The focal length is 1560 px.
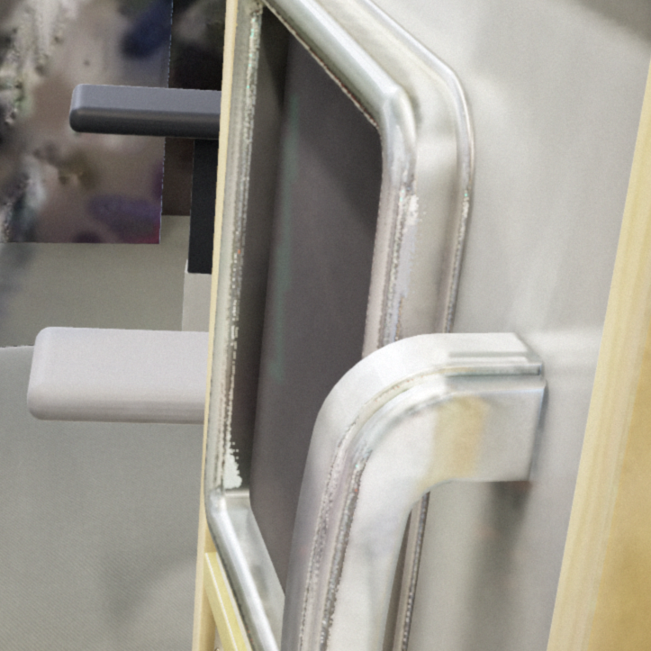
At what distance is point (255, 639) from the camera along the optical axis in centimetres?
39.9

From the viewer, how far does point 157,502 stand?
1.12 meters

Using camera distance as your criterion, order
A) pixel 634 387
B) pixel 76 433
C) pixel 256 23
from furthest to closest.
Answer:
pixel 76 433
pixel 256 23
pixel 634 387

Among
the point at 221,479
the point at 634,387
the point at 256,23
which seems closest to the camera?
the point at 634,387

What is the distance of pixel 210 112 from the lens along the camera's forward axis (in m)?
1.29

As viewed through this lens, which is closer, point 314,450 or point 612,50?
point 612,50

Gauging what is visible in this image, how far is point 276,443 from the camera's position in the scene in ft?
1.38

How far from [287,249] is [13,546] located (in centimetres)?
69.5

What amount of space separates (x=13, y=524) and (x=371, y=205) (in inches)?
31.20

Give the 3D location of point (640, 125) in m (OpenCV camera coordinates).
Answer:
(0.040, -0.025, 0.198)

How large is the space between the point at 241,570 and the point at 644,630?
0.22 m

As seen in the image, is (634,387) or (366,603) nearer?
(634,387)

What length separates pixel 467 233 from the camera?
0.28 m

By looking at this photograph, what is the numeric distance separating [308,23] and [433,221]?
7.7 cm

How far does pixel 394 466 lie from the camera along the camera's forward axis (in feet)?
0.80

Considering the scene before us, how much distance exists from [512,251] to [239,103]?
0.540 feet

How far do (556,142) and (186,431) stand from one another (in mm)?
1006

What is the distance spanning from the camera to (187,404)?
0.81 m

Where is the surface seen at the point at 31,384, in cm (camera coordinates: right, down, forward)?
(-15.4, 3.1, 81.3)

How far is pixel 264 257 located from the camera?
0.42 m

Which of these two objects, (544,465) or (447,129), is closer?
(544,465)

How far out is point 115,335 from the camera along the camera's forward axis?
0.87 metres

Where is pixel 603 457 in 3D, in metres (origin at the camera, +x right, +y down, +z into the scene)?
(0.038, 0.018, 0.211)
